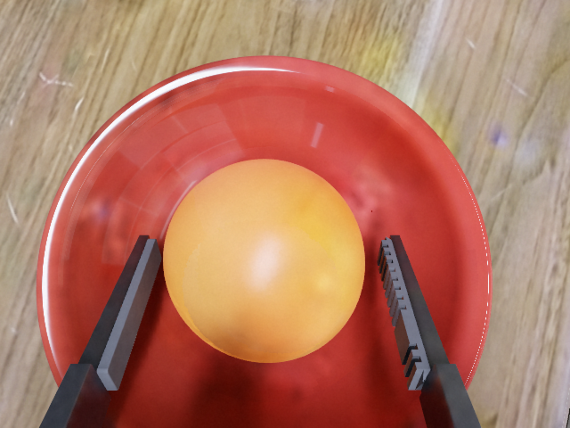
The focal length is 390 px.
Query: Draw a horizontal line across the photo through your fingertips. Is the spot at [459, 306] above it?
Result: no
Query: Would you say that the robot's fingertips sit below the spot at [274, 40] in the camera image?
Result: yes
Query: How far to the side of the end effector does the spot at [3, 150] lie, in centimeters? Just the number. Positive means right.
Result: -14.2
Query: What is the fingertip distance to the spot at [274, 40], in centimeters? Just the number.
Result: 12.7
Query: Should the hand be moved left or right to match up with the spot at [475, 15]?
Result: right
